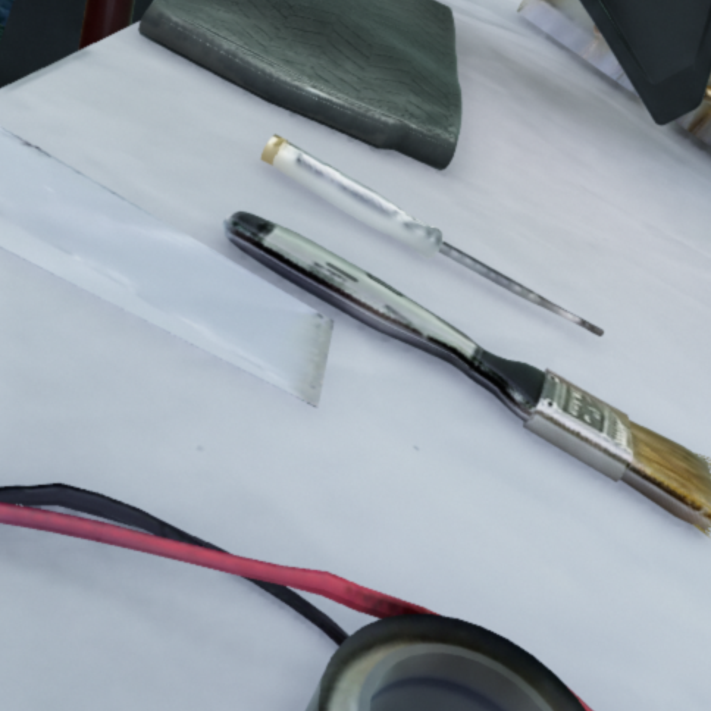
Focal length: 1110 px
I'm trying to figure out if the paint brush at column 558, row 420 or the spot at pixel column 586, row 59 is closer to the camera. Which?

Going with the paint brush at column 558, row 420.

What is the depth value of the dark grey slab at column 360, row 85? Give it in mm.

529 mm, roughly.

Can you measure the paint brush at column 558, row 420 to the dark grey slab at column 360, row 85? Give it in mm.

Estimated: 241 mm.

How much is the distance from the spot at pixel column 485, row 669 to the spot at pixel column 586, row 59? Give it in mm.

747 mm

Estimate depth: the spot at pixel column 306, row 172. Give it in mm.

427 mm or so.

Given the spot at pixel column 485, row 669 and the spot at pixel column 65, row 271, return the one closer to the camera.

The spot at pixel column 485, row 669, it seems.

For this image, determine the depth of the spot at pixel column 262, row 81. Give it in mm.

I'd estimate 487 mm.

